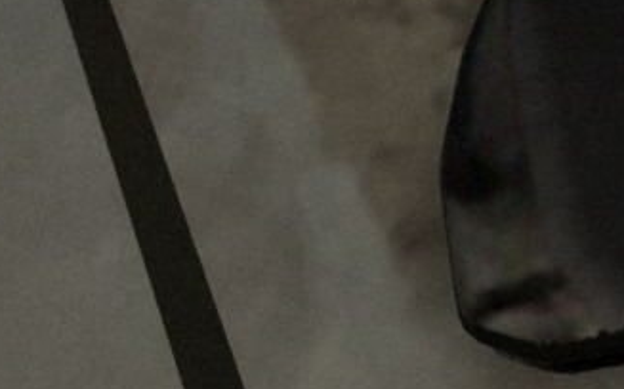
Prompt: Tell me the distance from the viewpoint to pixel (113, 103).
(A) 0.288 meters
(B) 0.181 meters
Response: A

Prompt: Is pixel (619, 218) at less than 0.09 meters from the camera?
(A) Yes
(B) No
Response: B

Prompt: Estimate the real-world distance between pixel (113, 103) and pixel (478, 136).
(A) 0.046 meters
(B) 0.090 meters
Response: B

